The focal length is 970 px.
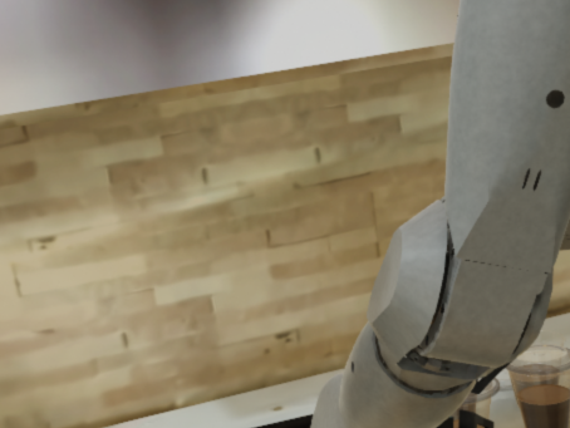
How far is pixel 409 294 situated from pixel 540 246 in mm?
94

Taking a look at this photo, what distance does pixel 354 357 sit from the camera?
82.9 cm

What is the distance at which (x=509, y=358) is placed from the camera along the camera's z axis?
26.83 inches

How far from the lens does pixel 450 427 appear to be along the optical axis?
111.4 cm

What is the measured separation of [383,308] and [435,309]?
5.9 cm

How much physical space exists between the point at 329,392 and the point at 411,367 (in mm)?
225

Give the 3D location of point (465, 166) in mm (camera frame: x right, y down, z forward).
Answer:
(114, -30, 621)

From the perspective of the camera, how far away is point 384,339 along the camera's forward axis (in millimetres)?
734

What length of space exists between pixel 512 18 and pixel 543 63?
1.28 inches

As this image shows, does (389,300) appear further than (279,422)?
No

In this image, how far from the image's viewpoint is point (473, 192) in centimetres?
61.7

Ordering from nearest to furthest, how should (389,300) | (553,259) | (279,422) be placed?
(553,259)
(389,300)
(279,422)

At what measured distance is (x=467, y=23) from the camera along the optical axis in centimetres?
61.6

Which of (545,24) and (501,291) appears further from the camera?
(501,291)

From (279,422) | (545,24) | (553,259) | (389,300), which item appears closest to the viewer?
(545,24)

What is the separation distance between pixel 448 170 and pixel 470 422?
57.0cm

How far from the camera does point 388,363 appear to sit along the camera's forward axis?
0.772 metres

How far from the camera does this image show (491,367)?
2.273ft

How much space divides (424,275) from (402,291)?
2.2 cm

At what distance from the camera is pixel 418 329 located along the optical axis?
66.9 centimetres

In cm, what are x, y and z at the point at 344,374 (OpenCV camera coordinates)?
(5.4, 14.5, 87.2)

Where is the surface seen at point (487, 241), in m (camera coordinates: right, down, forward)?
(0.129, 0.018, 0.623)

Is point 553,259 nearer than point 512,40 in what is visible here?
No
